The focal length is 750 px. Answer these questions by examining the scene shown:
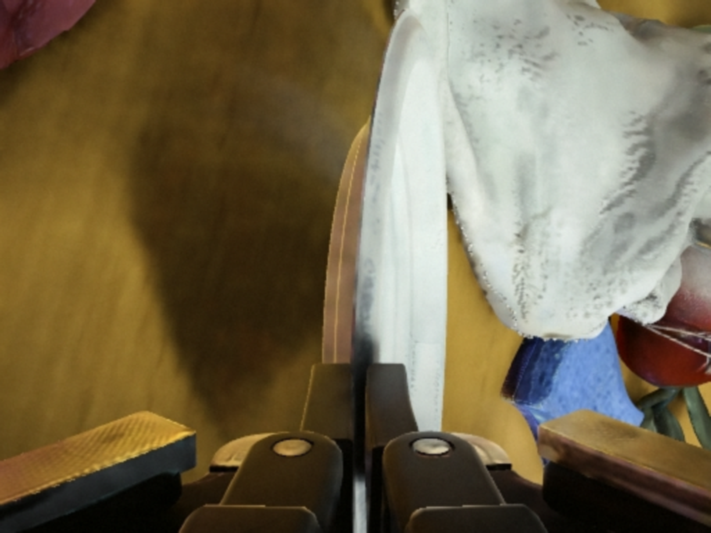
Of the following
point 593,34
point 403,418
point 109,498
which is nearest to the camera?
point 109,498

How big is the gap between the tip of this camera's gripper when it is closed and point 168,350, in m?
0.089

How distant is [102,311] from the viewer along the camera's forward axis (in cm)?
19.4

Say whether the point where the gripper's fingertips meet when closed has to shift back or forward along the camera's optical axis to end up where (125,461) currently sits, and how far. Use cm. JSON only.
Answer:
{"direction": "back", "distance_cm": 5.8}

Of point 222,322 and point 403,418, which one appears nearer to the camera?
point 403,418

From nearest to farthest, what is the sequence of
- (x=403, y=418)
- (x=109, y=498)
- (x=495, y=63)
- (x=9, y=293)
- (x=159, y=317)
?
(x=109, y=498), (x=403, y=418), (x=9, y=293), (x=159, y=317), (x=495, y=63)

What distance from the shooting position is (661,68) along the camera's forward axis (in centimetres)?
31.5

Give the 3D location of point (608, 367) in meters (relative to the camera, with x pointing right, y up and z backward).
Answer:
(0.127, -0.051, -0.379)

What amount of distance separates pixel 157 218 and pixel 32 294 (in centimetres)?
3.8

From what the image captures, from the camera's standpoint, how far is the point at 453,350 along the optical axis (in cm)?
31.3

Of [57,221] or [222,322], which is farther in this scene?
[222,322]

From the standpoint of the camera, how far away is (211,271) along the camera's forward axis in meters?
0.218

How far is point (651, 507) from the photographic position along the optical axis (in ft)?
0.254

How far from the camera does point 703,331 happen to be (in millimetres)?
372

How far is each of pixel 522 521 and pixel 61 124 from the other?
0.153 metres

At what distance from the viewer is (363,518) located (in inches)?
5.37

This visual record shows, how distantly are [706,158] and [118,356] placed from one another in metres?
0.226

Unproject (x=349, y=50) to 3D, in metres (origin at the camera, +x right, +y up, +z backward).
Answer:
(-0.002, 0.071, -0.248)

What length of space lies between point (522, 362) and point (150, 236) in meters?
0.202

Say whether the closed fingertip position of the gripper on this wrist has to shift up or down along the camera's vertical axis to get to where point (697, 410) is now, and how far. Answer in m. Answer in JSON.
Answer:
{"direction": "down", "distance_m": 0.060}

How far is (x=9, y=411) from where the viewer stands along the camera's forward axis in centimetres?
17.9

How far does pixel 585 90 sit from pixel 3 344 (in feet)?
0.727

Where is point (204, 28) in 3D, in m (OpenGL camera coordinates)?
(-0.041, 0.065, -0.206)

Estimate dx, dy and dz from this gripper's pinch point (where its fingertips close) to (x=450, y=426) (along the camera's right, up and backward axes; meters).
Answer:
(0.039, -0.040, -0.180)

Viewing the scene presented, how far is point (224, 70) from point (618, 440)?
0.533ft

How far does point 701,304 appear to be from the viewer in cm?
37.2

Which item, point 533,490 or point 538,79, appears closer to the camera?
point 533,490
